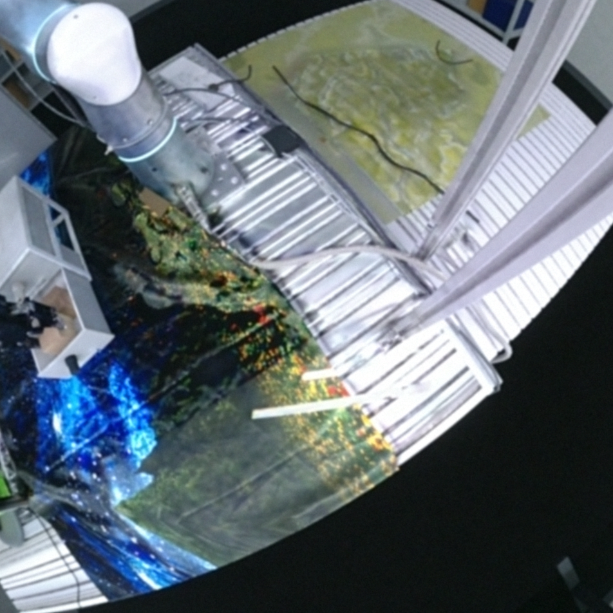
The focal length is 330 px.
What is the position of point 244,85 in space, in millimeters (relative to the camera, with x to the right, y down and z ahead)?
(-152, -549, 697)

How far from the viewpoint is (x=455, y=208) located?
38.0 cm

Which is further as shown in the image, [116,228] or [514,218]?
[116,228]

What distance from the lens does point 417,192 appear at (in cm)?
70.9

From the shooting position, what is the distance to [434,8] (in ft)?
2.91

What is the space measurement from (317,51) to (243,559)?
6.377ft

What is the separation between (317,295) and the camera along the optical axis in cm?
57.7

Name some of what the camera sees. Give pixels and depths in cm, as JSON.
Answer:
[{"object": "white drawer cabinet", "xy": [33, 259], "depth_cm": 46.0}]

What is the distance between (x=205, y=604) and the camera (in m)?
1.08

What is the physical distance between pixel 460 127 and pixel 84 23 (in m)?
0.86

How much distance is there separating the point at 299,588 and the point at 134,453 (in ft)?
3.70

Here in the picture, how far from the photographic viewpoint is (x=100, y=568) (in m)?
0.49

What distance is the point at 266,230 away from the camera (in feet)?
2.00

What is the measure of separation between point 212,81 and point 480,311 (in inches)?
32.06

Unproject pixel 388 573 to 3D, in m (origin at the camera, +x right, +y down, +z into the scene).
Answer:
(0.355, 1.132, 1.074)

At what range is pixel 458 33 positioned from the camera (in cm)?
83.9

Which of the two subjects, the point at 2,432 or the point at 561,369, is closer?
the point at 2,432

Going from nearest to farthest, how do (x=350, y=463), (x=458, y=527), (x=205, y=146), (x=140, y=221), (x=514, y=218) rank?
1. (x=514, y=218)
2. (x=350, y=463)
3. (x=140, y=221)
4. (x=205, y=146)
5. (x=458, y=527)
